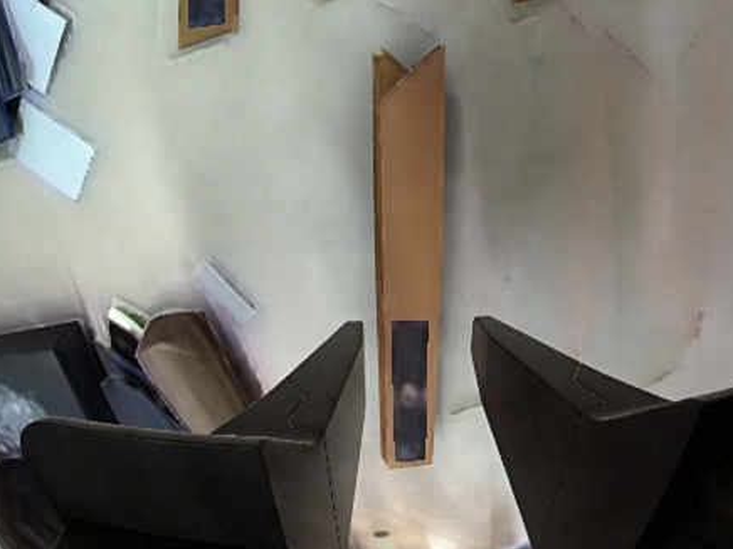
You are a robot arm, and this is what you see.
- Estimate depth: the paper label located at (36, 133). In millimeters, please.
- That's 123 mm.
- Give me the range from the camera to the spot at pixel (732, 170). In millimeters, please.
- Close to 129 mm.
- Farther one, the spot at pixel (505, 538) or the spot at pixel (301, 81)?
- That would be the spot at pixel (505, 538).
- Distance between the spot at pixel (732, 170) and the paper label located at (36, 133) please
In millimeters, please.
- Looks like 245 mm.
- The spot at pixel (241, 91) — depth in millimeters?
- Its depth is about 121 mm.
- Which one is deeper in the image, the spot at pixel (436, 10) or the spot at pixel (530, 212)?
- The spot at pixel (530, 212), it's more distant.
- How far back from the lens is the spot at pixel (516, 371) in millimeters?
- Approximately 81 mm.
